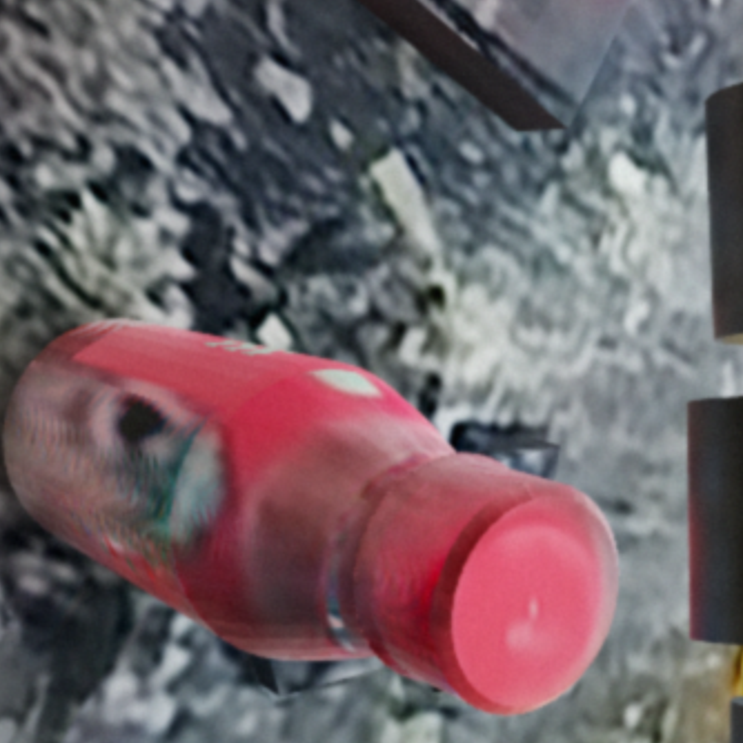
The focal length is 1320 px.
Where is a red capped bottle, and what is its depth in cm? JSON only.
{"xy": [272, 508], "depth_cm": 21.8}
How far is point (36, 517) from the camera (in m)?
0.309
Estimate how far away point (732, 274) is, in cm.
12.9
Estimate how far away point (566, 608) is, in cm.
19.9
